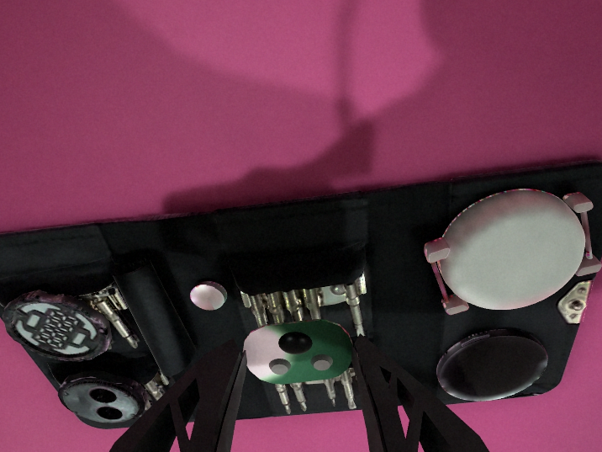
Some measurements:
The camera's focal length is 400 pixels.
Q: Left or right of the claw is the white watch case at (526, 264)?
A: right
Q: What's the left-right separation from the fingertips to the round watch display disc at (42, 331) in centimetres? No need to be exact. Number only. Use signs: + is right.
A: -9
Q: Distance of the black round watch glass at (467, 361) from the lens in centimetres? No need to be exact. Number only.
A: 15
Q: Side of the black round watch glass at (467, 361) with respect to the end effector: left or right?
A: right
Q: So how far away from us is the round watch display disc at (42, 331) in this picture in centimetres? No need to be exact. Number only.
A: 14
